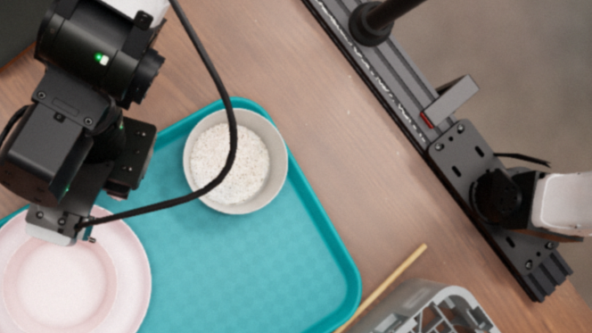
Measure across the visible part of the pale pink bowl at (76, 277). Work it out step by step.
Actual size ≈ 12.0 cm
Edges: (1, 290), (118, 288)
Size in pixels = sqrt((118 - 1)^2 + (290 - 288)^2) = 117 px
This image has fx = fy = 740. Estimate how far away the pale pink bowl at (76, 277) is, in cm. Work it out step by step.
Depth = focal length * actual size / size in pixels = 740 * 12.0 / 117 = 75.9 cm
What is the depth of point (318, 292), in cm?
88.7
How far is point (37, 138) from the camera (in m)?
0.536
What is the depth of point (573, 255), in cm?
180.5
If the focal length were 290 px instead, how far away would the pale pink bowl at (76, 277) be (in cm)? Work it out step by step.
Depth = focal length * actual size / size in pixels = 290 * 12.0 / 117 = 29.7 cm
